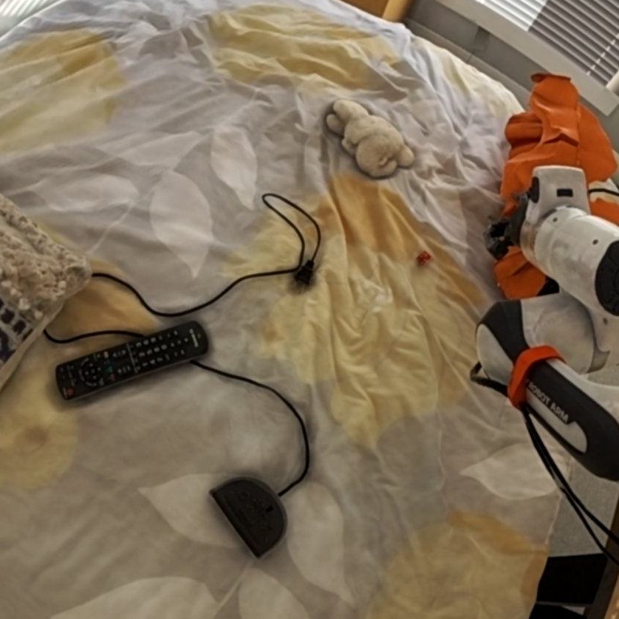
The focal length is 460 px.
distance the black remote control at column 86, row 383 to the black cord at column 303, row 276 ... 14 inches.
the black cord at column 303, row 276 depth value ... 27 inches.
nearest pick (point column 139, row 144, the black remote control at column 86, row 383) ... The black remote control at column 86, row 383.
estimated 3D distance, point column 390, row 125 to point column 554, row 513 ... 28 inches.
